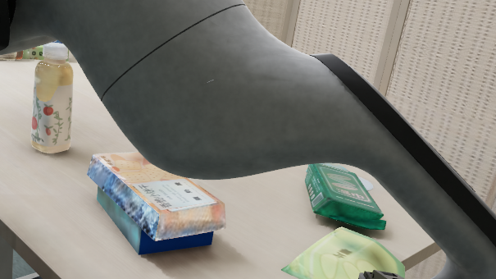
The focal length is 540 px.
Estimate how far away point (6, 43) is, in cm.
33.5
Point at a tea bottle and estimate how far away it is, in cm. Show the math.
Location: (47, 100)
Edge pixels: (50, 153), (54, 59)
Apparent size = sqrt((54 - 50)**2 + (153 - 59)**2) = 94 px
Real size ~ 16.0 cm
Distance = focal length * real size / apparent size = 540 * 16.0 / 94 = 91.9 cm
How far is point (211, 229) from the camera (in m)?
0.668
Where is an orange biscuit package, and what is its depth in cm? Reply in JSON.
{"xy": [171, 212], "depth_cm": 63.4}
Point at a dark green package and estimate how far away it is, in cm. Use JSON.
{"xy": [336, 184], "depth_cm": 87.4}
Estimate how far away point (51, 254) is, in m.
0.639
